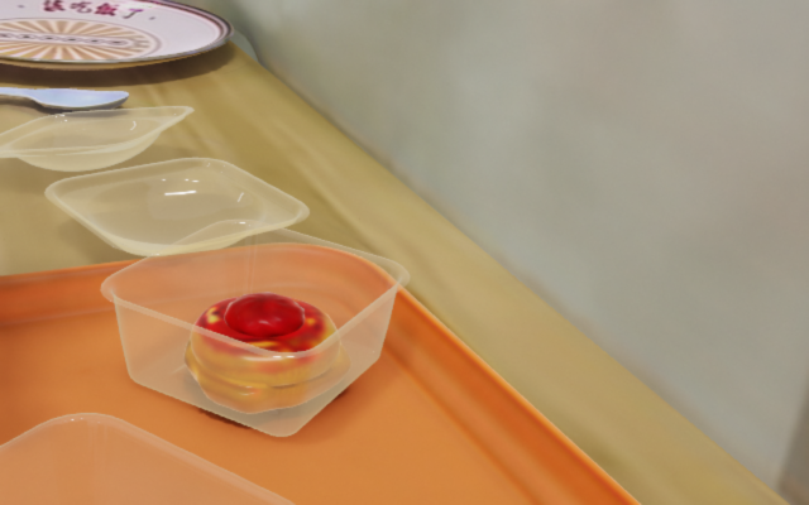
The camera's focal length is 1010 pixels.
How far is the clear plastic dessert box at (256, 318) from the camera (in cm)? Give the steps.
True size ≈ 7.5 cm
Edges: (124, 267), (372, 363)
Size in pixels = √((372 - 124)² + (363 - 267)²) = 266 px
Depth = focal length · true size / size in pixels = 1010 · 7.5 / 266 = 28.5 cm
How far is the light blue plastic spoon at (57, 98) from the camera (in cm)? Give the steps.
True size ≈ 5.6 cm
Edges: (12, 96), (124, 101)
Size in pixels = √((124 - 12)² + (101 - 96)²) = 112 px
Depth = focal length · true size / size in pixels = 1010 · 5.6 / 112 = 50.5 cm
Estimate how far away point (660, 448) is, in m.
0.283
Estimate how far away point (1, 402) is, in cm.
27.0
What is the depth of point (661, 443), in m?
0.285
